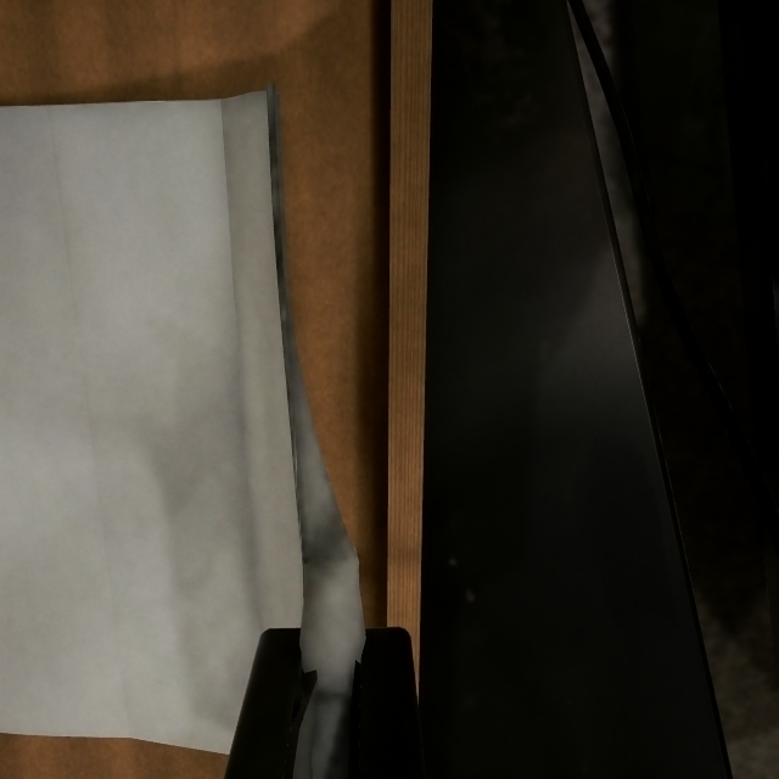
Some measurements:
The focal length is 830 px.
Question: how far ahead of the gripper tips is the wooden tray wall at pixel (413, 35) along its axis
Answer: Still 8.0 cm.

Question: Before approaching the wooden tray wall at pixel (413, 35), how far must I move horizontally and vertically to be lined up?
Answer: It needs 1.2 cm right and 8.9 cm up.

